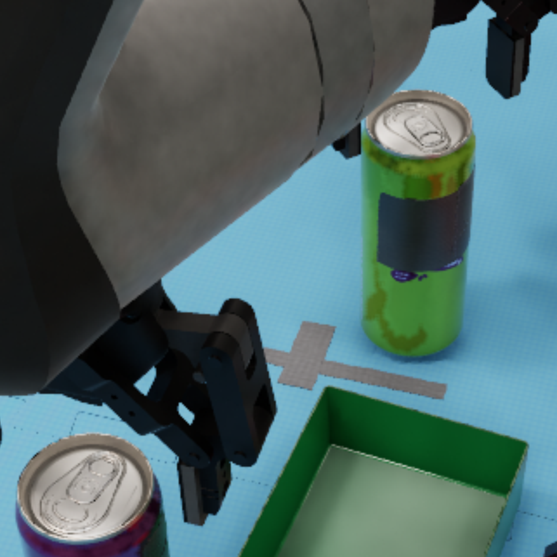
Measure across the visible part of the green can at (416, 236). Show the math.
True size ~ 14.8 cm
Opposite edges: (414, 357), (419, 90)
Size in the image = sqrt((419 - 414)**2 + (357 - 90)**2) = 267 px
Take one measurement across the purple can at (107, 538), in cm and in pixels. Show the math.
True size ~ 5.7 cm
Opposite edges: (22, 549), (166, 531)
Size in the image = sqrt((166 - 22)**2 + (549 - 531)**2) = 145 px
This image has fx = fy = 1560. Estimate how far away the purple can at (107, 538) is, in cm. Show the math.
Depth = focal length * true size / size in the image = 1560 * 5.7 / 145 = 61.3 cm
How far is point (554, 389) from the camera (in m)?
0.835
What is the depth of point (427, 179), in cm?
76.3
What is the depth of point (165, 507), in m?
0.781
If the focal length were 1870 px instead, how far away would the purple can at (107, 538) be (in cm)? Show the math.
Depth = focal length * true size / size in the image = 1870 * 5.7 / 145 = 73.5 cm
